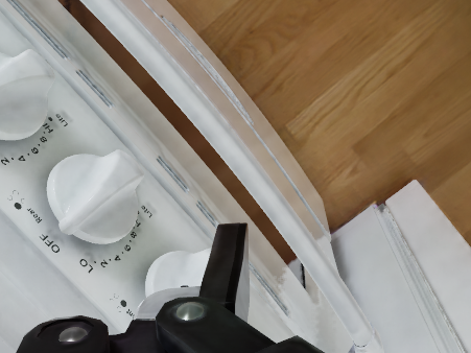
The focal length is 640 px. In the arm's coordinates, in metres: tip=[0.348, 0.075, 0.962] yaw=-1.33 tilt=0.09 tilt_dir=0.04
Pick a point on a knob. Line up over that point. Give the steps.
Knob: pixel (81, 195)
Going straight down, the gripper lands at: (298, 43)
Gap right in the picture ≈ -0.134 m
Gap up in the picture ≈ -0.031 m
Picture right, in the arm's axes = (cos(yaw), sin(yaw)) = (cos(-1.33), sin(-1.33)) = (0.238, -0.971)
Picture up, in the arm's axes = (-sin(yaw), cos(yaw)) = (0.971, 0.238)
Move = gap right · picture right + gap up · picture up = -0.134 · (0.238, -0.971) + (-0.031) · (0.971, 0.238) = (-0.062, 0.123) m
Target = tip + move = (0.348, 0.075) + (-0.062, 0.123) = (0.286, 0.198) m
Length of the move = √((-0.062)² + 0.123²) = 0.138 m
Lined up before the move (within 0.02 m)? 0.138 ≥ 0.02, so no
